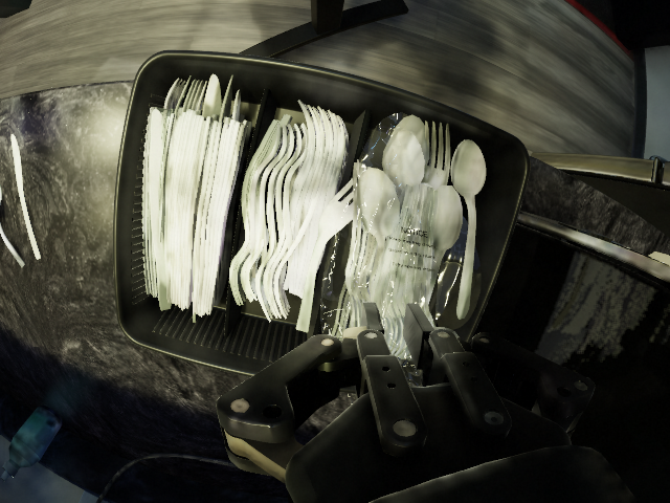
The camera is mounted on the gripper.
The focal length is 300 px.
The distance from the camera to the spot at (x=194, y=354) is 8.8 inches.
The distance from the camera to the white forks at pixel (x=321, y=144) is 8.1 inches.
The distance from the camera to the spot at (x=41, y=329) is 11.0 inches.
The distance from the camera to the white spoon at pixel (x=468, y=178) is 8.4 inches.
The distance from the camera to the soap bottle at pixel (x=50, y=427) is 11.7 inches.
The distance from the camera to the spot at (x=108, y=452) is 14.2 inches.
